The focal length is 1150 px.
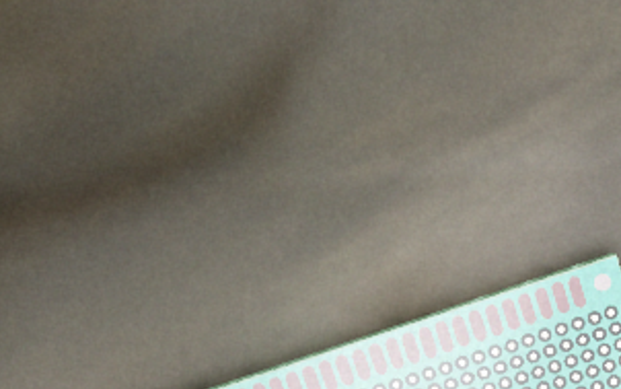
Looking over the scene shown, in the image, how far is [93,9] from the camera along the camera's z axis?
142 mm

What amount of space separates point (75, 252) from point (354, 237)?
38 mm

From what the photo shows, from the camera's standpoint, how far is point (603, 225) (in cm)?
16.5

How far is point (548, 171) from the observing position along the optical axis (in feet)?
0.524

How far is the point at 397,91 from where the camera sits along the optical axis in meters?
0.152

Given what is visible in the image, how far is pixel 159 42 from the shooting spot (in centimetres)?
14.5

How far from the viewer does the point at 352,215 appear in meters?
0.159

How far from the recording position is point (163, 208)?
0.155 m

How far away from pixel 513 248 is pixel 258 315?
3.8 centimetres

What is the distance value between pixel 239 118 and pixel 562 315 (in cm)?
5.6

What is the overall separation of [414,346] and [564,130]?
3.8 cm

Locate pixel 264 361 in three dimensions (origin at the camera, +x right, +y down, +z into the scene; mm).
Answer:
(-7, 24, 167)

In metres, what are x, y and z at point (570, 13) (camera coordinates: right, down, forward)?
(0.034, -0.024, 0.150)

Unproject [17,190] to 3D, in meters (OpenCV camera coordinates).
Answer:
(-0.038, -0.001, 0.151)

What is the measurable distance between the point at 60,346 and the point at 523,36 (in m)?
0.076

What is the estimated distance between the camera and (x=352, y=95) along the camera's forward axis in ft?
0.495

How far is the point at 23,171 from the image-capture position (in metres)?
0.150
